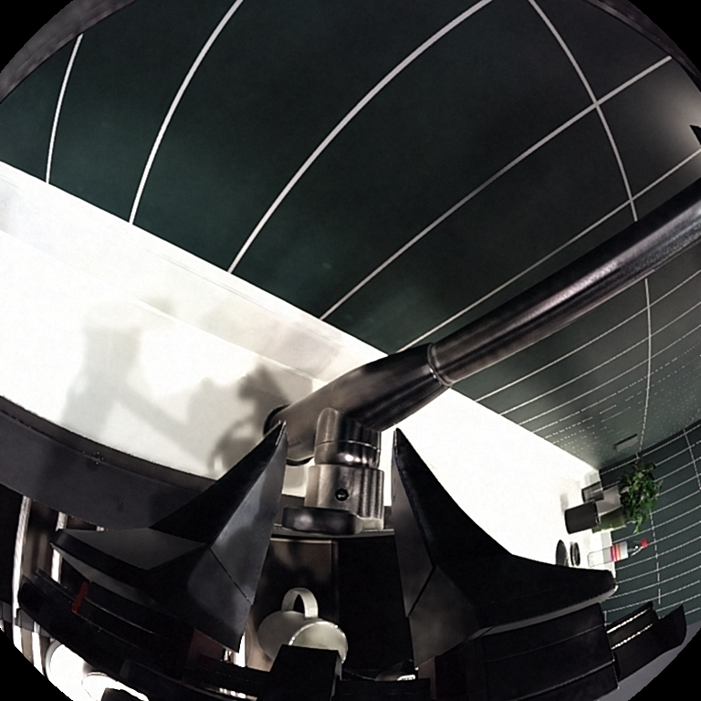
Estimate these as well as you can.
pixel (219, 505) camera distance	65 mm
the faucet handle at (356, 493) observed depth	136 mm
camera depth of the olive green container at (605, 523)	819 mm
